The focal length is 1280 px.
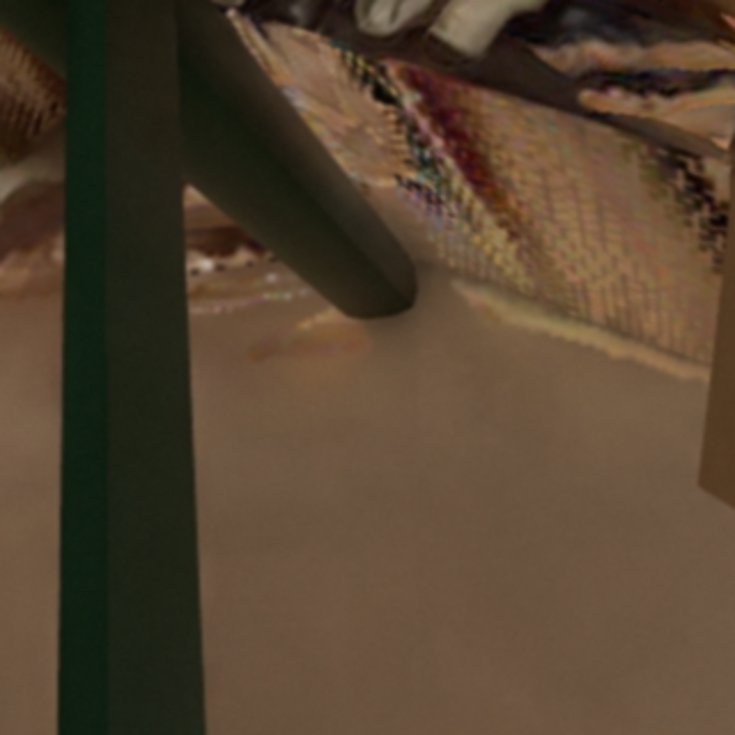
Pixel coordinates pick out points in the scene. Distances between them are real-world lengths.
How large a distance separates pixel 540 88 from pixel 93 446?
0.27 meters

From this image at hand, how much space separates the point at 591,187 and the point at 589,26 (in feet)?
0.27

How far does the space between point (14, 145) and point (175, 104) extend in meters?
0.32

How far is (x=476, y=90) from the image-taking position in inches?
14.64

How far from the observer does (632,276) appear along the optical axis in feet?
1.45

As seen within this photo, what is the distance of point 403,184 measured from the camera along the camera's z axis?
0.46 metres

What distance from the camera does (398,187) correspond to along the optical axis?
0.47 meters

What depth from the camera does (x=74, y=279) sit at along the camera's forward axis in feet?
0.78

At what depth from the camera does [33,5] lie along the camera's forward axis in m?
0.29

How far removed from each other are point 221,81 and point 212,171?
41 mm

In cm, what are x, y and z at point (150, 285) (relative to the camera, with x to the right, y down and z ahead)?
(-4.3, -1.6, 25.4)

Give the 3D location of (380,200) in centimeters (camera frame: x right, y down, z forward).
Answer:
(0.5, -6.4, 48.8)

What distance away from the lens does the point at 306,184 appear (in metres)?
0.40

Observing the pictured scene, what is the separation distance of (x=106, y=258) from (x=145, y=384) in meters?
0.03

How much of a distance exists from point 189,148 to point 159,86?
3.09 inches

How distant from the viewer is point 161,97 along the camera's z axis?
0.29 metres

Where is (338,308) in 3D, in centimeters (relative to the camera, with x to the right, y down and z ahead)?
(-1.1, -2.4, 50.9)

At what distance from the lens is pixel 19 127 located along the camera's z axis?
58.4cm
